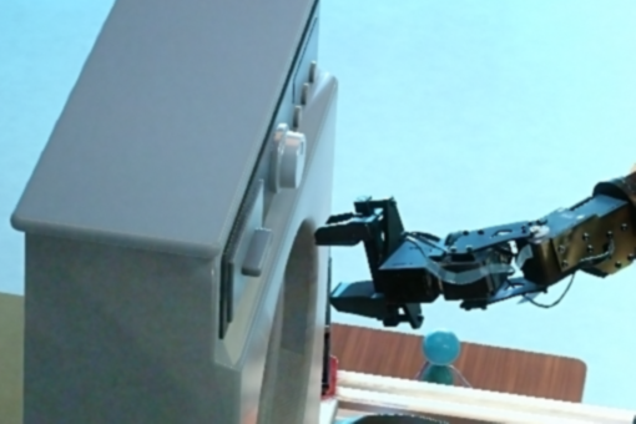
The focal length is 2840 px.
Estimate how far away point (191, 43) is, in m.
2.05
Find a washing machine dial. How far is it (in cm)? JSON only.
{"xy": [289, 147], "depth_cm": 200.6}
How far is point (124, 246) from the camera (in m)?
1.86
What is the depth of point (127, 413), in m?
1.94
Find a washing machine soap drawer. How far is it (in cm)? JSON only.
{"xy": [243, 253], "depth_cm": 191.1}
